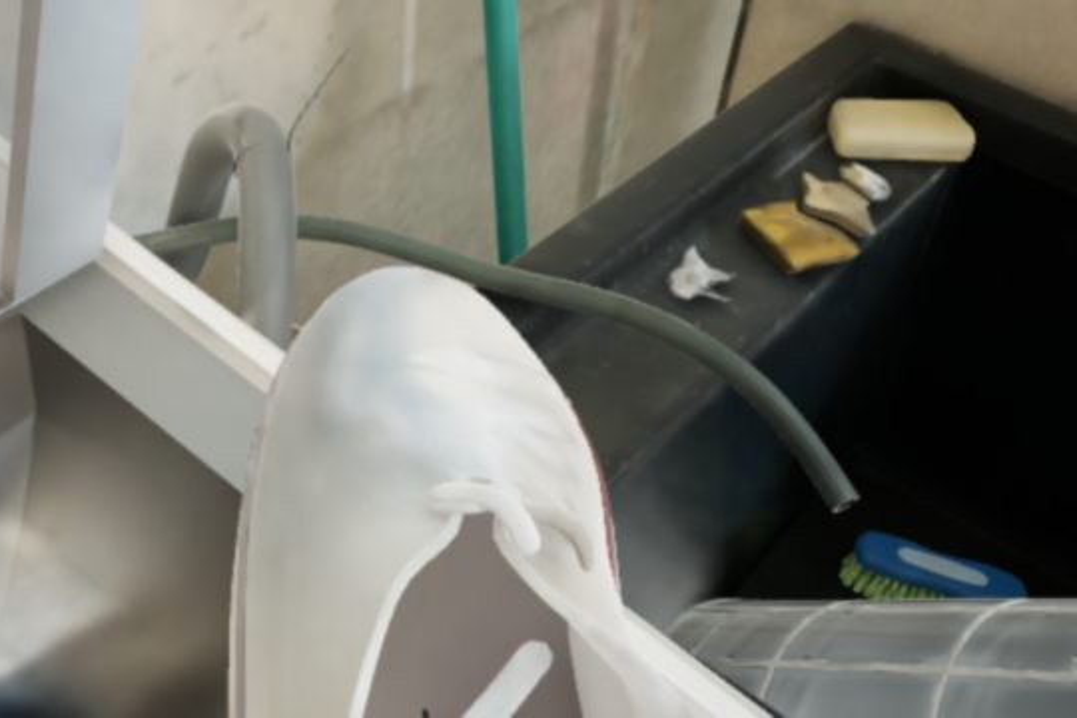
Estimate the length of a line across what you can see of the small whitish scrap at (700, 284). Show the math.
Physical span ≈ 3.2 cm
Edges: (677, 265), (720, 301)
Apparent span = √((720 − 677)² + (301 − 265)²) = 56 px
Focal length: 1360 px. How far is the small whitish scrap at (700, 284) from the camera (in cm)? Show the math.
Distance = focal length × physical span ÷ apparent span = 1360 × 3.2 ÷ 56 = 77.7 cm
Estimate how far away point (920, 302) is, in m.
0.952
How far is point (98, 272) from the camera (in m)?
0.426
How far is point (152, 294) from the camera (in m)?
0.417
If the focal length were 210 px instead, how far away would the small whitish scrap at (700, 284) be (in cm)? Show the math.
Distance = focal length × physical span ÷ apparent span = 210 × 3.2 ÷ 56 = 12.0 cm
